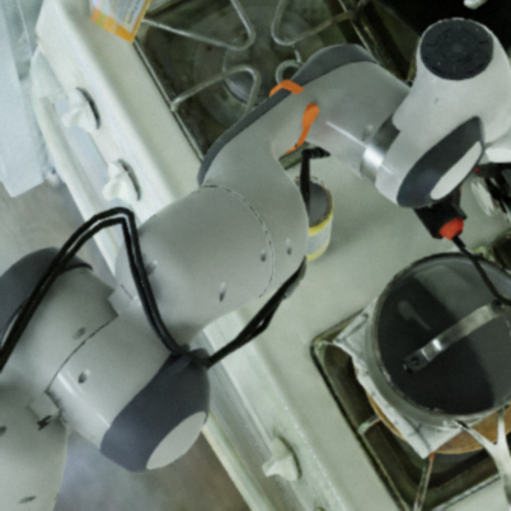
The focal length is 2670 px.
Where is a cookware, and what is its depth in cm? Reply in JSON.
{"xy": [449, 320], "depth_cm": 261.2}
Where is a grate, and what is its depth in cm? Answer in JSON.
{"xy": [207, 38], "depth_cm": 277.6}
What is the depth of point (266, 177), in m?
2.33
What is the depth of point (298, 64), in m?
2.78
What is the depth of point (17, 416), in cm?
223.3
